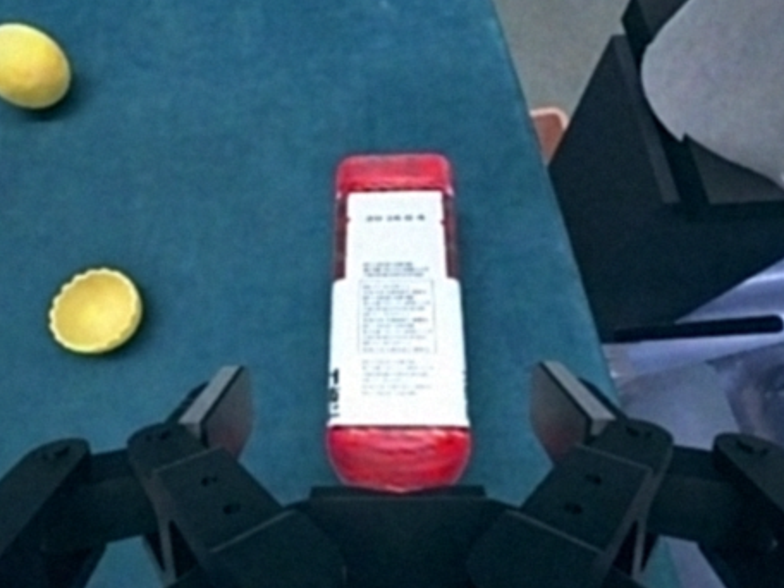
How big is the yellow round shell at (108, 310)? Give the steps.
Real span: about 4.9 cm
Endpoints: (52, 310), (140, 310)
Span in the image = 140 - 52 = 88 px
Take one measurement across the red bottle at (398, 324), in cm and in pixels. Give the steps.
Real span: about 5.7 cm
Endpoints: (331, 324), (462, 324)
Span in the image = 462 - 331 = 131 px
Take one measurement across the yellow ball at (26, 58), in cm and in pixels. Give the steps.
Real span: about 4.9 cm
Endpoints: (7, 99), (40, 32)
Span in the image = sqrt((40 - 7)^2 + (99 - 32)^2) = 75 px
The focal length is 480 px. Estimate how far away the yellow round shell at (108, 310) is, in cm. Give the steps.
Distance = focal length * real span / span in the image = 480 * 4.9 / 88 = 26.7 cm
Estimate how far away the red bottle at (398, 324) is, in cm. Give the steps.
Distance = focal length * real span / span in the image = 480 * 5.7 / 131 = 20.9 cm
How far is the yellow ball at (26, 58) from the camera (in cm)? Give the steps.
Distance = focal length * real span / span in the image = 480 * 4.9 / 75 = 31.4 cm
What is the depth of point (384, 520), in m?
0.077
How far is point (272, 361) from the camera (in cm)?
26.5
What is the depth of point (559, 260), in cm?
27.8
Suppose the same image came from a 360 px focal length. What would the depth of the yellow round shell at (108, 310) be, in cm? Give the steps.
Distance = focal length * real span / span in the image = 360 * 4.9 / 88 = 20.0 cm
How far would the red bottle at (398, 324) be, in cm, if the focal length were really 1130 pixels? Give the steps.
Distance = focal length * real span / span in the image = 1130 * 5.7 / 131 = 49.2 cm
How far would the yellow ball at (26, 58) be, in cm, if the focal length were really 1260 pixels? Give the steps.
Distance = focal length * real span / span in the image = 1260 * 4.9 / 75 = 82.3 cm
